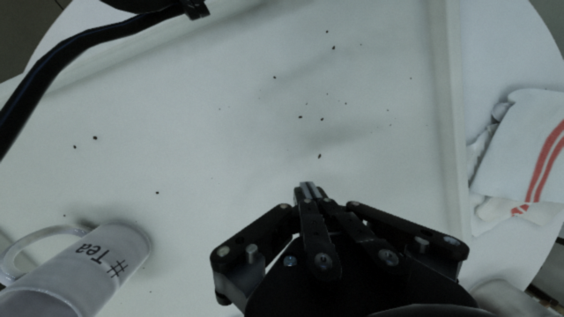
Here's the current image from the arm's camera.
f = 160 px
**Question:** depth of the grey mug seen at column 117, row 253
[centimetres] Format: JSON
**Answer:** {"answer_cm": 20.6}

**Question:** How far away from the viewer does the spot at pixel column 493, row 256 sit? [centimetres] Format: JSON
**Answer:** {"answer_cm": 30.2}

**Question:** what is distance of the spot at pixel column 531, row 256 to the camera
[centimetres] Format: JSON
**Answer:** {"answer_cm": 30.7}

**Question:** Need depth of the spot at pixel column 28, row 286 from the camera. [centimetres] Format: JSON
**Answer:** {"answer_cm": 15.0}

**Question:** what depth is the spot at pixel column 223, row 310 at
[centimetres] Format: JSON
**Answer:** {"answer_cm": 29.9}

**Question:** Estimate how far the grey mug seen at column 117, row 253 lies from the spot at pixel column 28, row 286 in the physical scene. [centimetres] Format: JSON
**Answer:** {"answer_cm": 6.2}

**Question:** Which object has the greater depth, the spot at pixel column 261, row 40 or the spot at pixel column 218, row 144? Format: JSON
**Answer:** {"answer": "spot at pixel column 218, row 144"}

